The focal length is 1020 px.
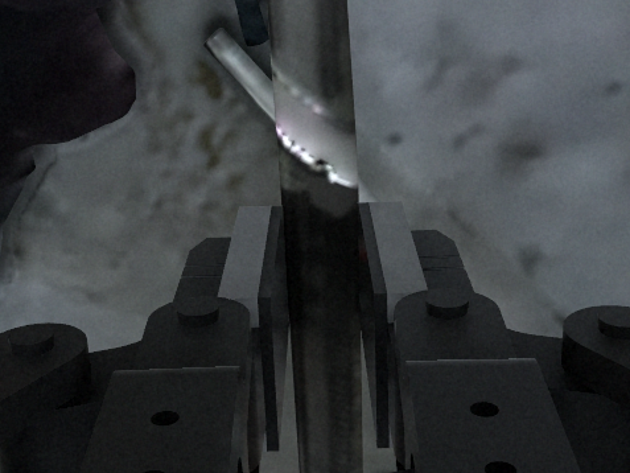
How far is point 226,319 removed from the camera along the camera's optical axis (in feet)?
0.385

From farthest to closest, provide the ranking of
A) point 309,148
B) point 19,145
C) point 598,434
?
point 19,145, point 309,148, point 598,434

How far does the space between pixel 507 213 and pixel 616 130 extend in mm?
33

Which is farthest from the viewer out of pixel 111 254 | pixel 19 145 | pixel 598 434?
pixel 111 254

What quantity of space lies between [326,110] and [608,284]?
0.474ft

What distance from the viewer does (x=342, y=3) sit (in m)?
0.146

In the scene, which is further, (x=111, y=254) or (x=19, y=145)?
(x=111, y=254)

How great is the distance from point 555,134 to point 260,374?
0.487 ft

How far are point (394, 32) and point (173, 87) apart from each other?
55 millimetres

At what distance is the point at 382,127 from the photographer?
0.827ft

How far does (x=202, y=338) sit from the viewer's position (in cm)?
11.3

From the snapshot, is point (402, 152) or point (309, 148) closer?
point (309, 148)

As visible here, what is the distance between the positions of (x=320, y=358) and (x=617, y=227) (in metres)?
0.126

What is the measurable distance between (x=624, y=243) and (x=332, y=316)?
5.04 inches

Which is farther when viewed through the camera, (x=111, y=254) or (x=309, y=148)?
(x=111, y=254)

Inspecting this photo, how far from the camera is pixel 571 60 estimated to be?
244mm

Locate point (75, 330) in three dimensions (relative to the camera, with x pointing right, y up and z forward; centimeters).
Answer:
(-2.7, -1.1, 11.6)

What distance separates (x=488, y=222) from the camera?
26.3 centimetres

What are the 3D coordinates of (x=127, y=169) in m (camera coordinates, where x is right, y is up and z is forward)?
(-0.048, 0.017, 0.257)

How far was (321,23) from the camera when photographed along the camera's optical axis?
0.146 metres

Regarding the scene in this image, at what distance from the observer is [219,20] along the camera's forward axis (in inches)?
9.47

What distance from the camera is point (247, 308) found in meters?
0.120

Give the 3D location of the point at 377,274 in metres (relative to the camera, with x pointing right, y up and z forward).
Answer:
(0.008, -0.005, 0.130)
